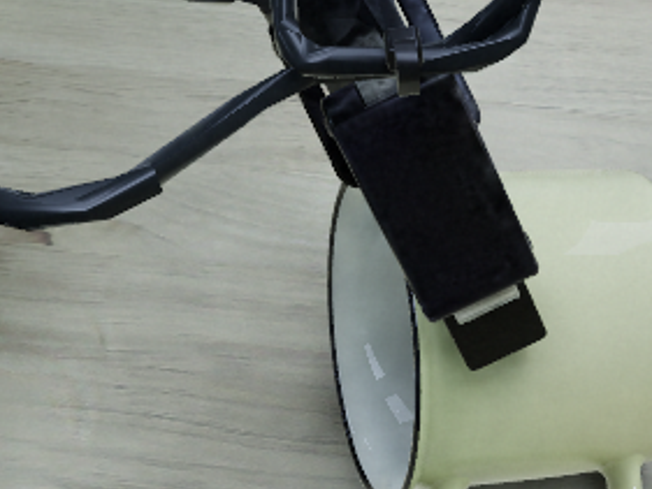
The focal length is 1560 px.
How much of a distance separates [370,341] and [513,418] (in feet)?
0.269

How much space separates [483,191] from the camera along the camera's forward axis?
1.062 ft

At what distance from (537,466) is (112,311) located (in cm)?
15.8

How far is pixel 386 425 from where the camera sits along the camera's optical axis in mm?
474

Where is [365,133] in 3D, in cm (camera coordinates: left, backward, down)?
(-0.8, -31.1, -2.2)

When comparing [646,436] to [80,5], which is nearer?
[646,436]

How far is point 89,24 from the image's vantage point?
632 millimetres

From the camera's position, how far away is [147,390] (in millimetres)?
490

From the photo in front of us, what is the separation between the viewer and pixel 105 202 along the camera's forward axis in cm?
25.1

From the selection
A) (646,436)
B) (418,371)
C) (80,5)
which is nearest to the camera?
(418,371)

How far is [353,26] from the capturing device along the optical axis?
1.103 feet

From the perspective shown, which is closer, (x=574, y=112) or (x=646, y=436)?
(x=646, y=436)

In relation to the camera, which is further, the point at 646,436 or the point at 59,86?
the point at 59,86

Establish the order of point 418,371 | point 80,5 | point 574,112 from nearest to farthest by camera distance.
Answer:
point 418,371
point 574,112
point 80,5

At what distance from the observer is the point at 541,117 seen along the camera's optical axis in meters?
0.596

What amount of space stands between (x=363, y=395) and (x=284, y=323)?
4.6 centimetres

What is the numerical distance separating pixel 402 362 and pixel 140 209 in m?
0.121

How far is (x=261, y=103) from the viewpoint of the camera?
261 millimetres

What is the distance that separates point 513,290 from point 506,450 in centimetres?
7.5

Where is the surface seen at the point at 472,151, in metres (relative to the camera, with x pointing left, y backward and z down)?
(-0.030, -0.318, -0.019)

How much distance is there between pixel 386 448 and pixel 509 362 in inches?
2.87

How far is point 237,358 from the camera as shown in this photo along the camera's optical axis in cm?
50.1

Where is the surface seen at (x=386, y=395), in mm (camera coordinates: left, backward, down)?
(-18, -481, 46)
